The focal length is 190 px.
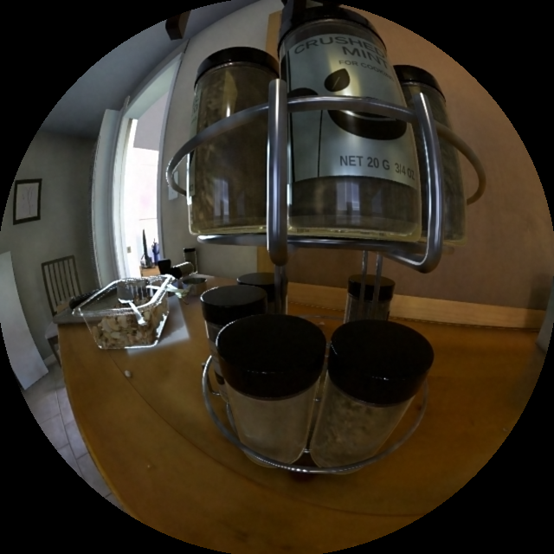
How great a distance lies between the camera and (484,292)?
20.4cm

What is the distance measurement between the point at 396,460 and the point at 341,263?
0.304m

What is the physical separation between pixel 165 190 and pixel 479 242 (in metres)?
1.002

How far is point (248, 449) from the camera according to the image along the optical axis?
67 mm

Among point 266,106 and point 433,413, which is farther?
point 433,413

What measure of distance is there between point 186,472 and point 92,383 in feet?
0.522

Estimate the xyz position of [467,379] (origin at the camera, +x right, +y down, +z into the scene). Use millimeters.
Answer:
(222, 119, 122)

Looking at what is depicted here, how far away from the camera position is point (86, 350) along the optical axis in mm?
173

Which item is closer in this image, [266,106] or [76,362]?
[266,106]

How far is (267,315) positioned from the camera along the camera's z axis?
94 millimetres

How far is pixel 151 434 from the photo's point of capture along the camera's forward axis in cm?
9.6

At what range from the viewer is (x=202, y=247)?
633 millimetres

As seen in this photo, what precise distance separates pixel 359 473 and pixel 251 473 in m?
0.074

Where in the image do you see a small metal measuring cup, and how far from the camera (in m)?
(194,286), 0.417 m

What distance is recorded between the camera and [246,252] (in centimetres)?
55.4

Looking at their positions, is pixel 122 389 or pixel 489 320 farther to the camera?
pixel 489 320

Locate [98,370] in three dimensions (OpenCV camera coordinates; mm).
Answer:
(-223, 116, 147)

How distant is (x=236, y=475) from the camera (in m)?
0.078
